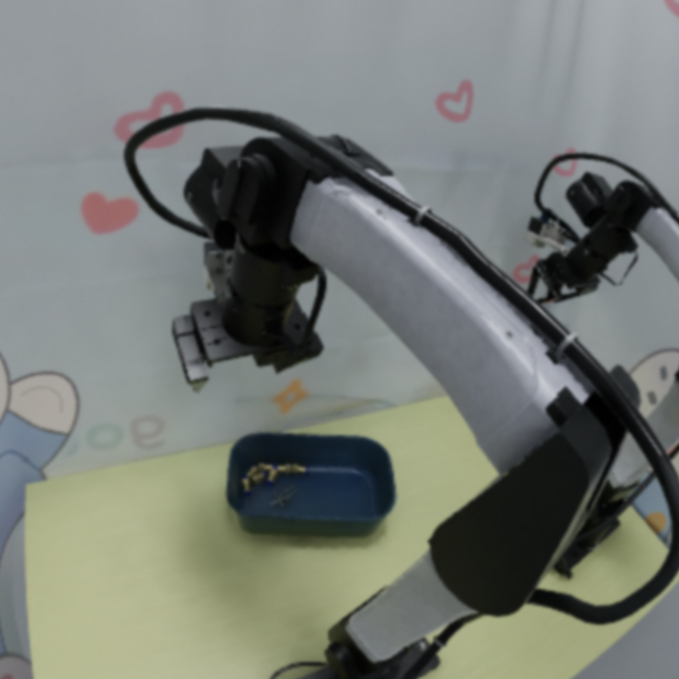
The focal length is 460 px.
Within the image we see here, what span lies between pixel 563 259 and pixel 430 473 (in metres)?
0.427

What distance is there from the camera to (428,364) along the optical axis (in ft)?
0.755

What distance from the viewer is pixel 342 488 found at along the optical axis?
0.717 m

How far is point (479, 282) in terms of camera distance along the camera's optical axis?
0.704ft

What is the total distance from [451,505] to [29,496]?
0.713m

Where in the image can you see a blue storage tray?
[361, 503]

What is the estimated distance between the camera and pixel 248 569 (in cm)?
56.6

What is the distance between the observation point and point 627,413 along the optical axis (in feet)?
0.563

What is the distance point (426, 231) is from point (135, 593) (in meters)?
0.570

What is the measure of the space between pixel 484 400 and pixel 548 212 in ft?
1.965

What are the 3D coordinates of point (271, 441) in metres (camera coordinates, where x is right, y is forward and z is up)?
(-0.110, 0.720, -0.165)

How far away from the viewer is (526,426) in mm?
185

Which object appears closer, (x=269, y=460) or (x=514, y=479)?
(x=514, y=479)

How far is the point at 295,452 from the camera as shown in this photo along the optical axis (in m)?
0.733

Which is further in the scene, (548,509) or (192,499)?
(192,499)

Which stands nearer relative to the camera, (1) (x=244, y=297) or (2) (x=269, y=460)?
(1) (x=244, y=297)

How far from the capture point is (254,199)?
0.258 meters

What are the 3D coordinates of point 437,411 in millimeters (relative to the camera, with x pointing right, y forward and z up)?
(206, 930, -146)
